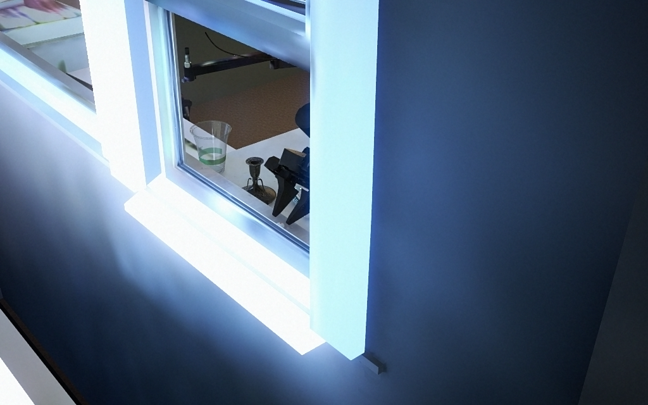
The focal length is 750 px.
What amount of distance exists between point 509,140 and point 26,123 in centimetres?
161.6

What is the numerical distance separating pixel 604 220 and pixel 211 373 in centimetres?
111.4

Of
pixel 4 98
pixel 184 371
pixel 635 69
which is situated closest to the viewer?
pixel 635 69

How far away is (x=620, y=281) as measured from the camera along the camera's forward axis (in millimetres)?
729

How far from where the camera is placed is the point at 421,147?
0.91m

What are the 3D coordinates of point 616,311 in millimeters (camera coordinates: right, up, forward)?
(290, -107, 744)

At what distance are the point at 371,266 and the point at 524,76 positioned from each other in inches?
15.82

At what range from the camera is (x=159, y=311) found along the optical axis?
1766mm

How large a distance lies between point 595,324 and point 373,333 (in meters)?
0.40

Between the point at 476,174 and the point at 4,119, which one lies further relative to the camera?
the point at 4,119

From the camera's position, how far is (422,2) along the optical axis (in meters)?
0.82

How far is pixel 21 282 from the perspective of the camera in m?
2.75

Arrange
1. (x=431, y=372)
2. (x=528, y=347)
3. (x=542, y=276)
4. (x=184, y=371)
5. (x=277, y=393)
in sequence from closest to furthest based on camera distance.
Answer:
(x=542, y=276), (x=528, y=347), (x=431, y=372), (x=277, y=393), (x=184, y=371)

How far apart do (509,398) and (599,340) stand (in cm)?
20.3

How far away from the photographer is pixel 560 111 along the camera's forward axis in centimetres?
73.8

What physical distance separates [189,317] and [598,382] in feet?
3.39

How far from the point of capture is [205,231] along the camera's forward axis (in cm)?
143.4

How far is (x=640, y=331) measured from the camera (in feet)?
2.40

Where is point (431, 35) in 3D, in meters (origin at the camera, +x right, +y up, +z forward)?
(0.119, 0.184, 0.831)

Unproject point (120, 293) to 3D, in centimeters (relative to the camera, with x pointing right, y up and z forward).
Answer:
(-52.5, -23.4, 193.8)

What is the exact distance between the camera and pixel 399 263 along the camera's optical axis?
1014mm

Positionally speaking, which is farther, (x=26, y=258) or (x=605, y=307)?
(x=26, y=258)
